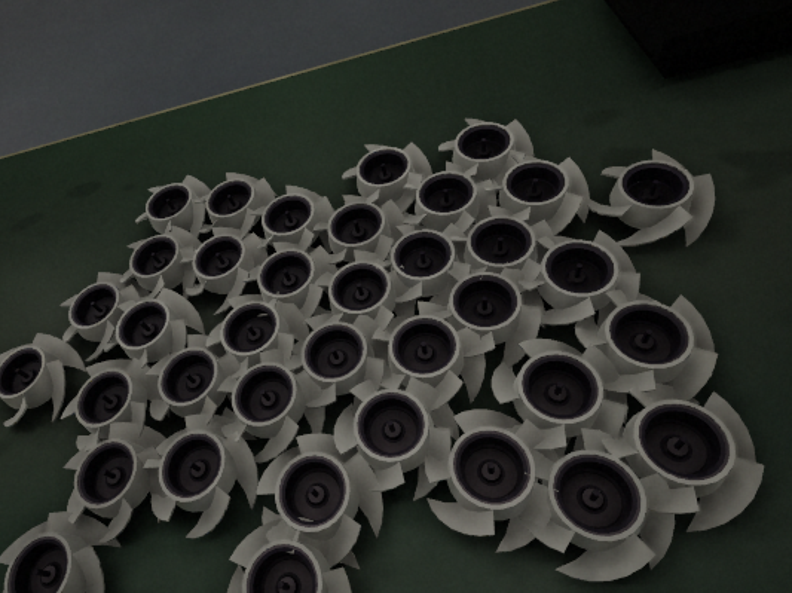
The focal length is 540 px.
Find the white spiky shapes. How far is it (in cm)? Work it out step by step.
Location: (471, 474)
Edges: (481, 408), (491, 534)
Apparent size = √((491 - 481)² + (534 - 408)²) = 126 px
Actual size ≈ 4.0 cm
Distance from the camera = focal length · actual size / apparent size = 540 · 4.0 / 126 = 17.1 cm
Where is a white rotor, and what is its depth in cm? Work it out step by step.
Location: (150, 330)
Edges: (104, 349), (194, 307)
Apparent size = √((194 - 104)² + (349 - 307)²) = 99 px
Actual size ≈ 4.1 cm
Distance from the camera = focal length · actual size / apparent size = 540 · 4.1 / 99 = 22.4 cm
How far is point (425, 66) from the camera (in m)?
0.304
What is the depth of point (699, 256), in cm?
20.2
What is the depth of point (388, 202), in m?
0.234
